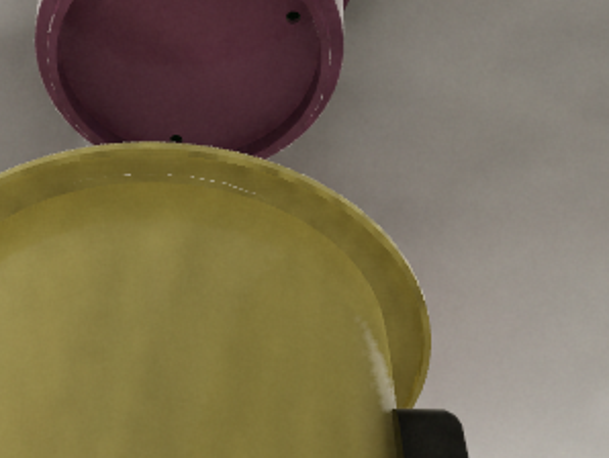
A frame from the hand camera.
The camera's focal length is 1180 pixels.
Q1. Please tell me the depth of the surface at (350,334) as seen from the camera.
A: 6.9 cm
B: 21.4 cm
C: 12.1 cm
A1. C

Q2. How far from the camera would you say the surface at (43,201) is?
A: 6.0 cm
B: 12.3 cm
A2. B

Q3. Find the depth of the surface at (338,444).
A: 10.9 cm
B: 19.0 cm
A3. A

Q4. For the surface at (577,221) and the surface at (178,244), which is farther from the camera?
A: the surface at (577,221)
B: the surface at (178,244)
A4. A

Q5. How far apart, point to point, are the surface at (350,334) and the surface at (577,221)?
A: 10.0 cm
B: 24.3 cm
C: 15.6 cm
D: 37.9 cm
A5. C

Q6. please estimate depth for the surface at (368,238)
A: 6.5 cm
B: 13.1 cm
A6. B

